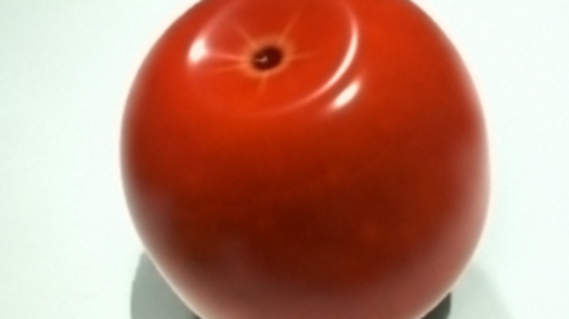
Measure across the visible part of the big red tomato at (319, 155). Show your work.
Actual size ≈ 6.8 cm
Edge pixels: (142, 244), (473, 79)
Size in pixels = √((473 − 142)² + (244 − 79)²) = 370 px
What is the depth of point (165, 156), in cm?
12.3
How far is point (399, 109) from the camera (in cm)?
12.1
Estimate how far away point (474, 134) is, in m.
0.135
